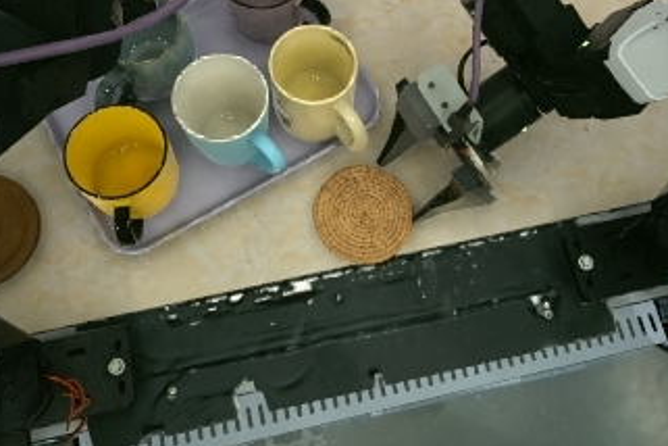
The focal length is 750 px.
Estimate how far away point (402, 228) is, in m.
0.721
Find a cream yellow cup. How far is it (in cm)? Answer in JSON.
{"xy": [304, 55], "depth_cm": 73.3}
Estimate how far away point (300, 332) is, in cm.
69.0
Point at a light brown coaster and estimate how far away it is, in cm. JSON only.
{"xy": [371, 230], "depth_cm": 71.9}
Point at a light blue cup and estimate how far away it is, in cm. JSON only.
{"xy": [215, 94], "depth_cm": 72.2}
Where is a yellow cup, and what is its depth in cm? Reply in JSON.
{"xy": [111, 142], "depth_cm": 71.9}
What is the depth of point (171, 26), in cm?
76.9
